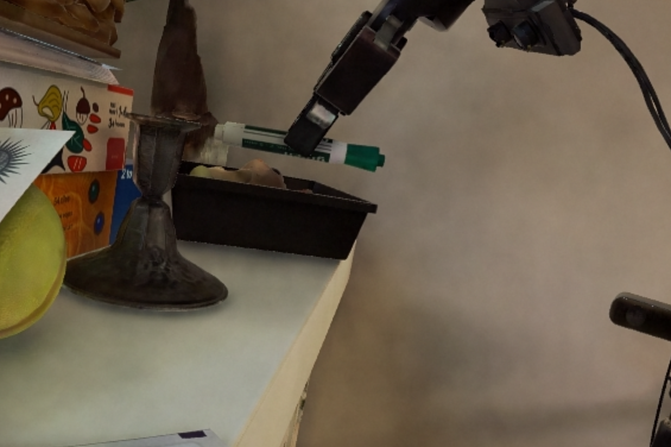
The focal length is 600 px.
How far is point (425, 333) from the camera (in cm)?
72.9
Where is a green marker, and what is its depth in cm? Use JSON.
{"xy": [265, 134], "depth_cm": 41.0}
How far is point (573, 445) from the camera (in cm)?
73.5
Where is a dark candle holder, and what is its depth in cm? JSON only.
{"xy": [135, 266], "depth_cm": 28.6}
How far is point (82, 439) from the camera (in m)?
0.154
